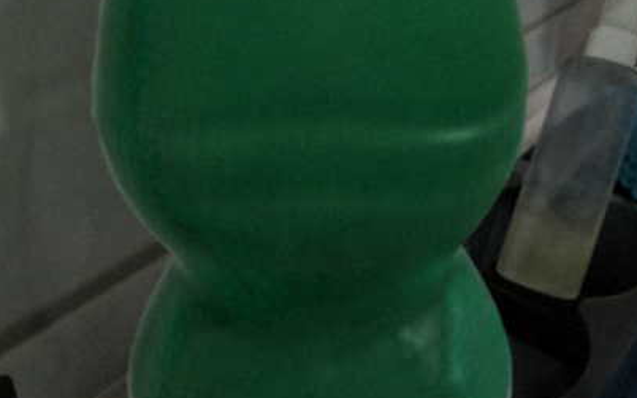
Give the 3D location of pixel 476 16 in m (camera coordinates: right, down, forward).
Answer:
(0.023, -0.027, 0.104)

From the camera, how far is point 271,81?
0.318ft

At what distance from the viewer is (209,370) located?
136mm

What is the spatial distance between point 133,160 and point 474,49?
0.054 metres

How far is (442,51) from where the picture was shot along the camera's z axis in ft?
0.330

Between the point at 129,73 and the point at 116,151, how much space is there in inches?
0.55

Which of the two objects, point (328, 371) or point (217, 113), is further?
point (328, 371)

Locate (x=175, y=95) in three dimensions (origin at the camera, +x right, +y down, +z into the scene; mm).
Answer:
(-20, -15, 102)

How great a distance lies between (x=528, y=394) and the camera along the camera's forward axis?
0.314m

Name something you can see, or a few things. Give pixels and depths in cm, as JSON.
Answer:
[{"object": "clear spray bottle", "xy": [587, 164], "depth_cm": 31.8}]

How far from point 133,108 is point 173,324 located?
0.052 m

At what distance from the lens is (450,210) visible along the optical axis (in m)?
0.112

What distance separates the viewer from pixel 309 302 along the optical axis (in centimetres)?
12.3

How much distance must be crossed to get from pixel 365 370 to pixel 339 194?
0.140 ft

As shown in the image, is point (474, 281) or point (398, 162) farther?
point (474, 281)

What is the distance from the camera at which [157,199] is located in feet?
0.369

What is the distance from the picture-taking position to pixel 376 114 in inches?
3.90

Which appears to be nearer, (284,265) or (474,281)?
(284,265)
